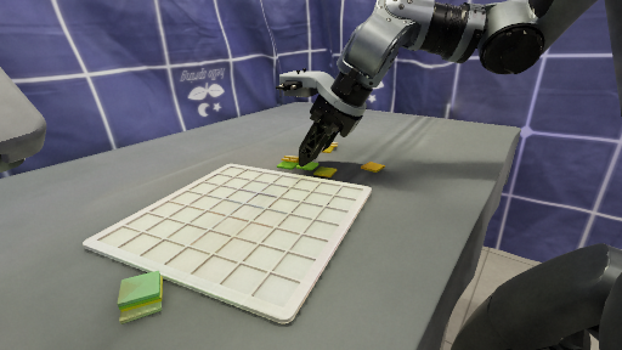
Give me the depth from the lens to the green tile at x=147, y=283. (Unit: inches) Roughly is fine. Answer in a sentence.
The green tile at x=147, y=283 appears at a camera distance of 9 inches.
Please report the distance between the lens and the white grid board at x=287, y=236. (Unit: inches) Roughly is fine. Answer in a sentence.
The estimated depth of the white grid board at x=287, y=236 from the camera is 12 inches.
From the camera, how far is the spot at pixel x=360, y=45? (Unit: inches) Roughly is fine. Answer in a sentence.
The distance between the lens and the spot at pixel x=360, y=45 is 14 inches.
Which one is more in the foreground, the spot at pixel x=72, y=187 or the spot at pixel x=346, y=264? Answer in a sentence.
Of the spot at pixel x=72, y=187 and the spot at pixel x=346, y=264, the camera is closer to the spot at pixel x=346, y=264.
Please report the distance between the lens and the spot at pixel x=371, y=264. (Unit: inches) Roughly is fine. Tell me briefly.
The spot at pixel x=371, y=264 sits 11 inches from the camera.
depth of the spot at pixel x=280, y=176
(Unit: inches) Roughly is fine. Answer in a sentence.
In this image, the depth of the spot at pixel x=280, y=176 is roughly 17 inches.
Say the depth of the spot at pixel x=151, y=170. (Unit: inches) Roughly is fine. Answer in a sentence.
The depth at the spot at pixel x=151, y=170 is 19 inches.
